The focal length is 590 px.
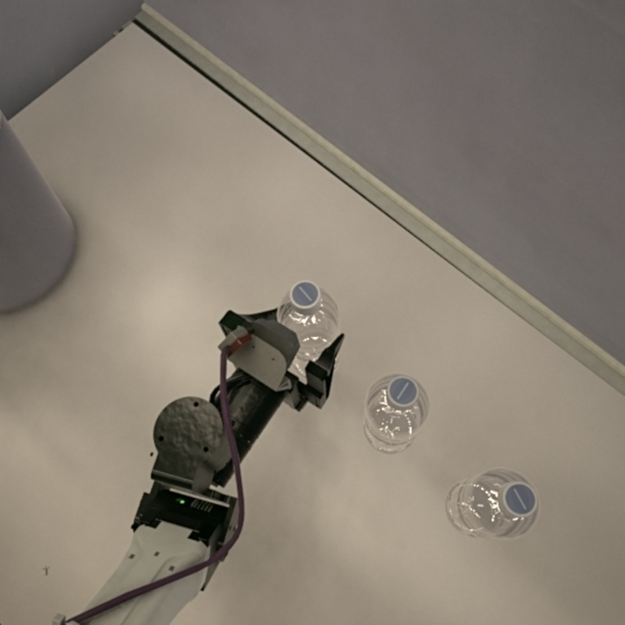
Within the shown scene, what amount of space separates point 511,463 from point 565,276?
23.5 cm

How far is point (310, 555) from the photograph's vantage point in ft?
2.278

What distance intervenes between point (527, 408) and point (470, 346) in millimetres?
104

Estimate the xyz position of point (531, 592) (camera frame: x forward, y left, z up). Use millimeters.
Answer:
(668, -248, -317)

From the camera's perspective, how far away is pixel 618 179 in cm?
53.8

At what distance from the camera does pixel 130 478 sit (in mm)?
737

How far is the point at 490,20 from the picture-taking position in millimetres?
513

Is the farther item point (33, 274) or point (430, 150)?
point (33, 274)

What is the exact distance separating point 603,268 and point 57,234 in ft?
2.224

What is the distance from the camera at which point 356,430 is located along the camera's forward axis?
0.742 m

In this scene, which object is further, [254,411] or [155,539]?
[254,411]

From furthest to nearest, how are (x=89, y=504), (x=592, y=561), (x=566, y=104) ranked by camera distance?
(x=89, y=504) → (x=592, y=561) → (x=566, y=104)

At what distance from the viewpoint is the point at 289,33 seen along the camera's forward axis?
0.762 metres

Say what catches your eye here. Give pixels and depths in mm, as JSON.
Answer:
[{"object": "clear plastic bottle", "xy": [474, 499], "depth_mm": 549}]

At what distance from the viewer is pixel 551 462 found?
0.716m

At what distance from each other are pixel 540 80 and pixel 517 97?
0.035m

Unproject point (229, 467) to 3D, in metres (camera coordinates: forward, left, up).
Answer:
(0.548, 0.077, -0.144)

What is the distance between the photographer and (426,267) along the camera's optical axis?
81.6cm
